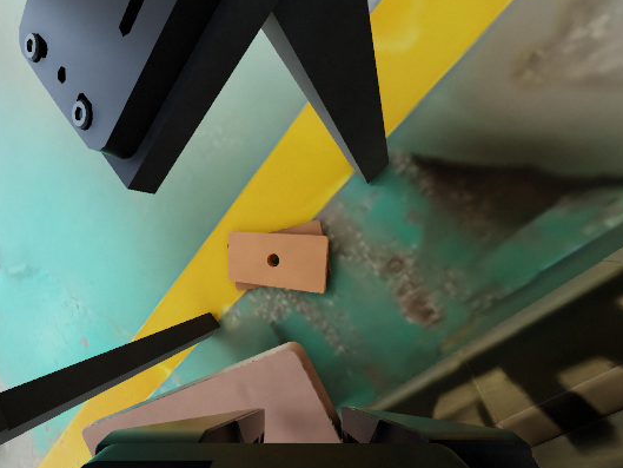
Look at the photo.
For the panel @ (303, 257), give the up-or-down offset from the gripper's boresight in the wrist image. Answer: 0.128 meters up.
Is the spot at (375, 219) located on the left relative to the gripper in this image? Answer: Nope.
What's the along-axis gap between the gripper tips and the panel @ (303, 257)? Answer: 0.307 meters.
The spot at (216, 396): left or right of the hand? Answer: Left.
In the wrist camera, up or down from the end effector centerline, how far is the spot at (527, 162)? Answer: 0.234 meters up.
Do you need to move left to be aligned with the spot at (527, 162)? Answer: Nope.
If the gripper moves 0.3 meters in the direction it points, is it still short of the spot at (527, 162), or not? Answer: Nope.
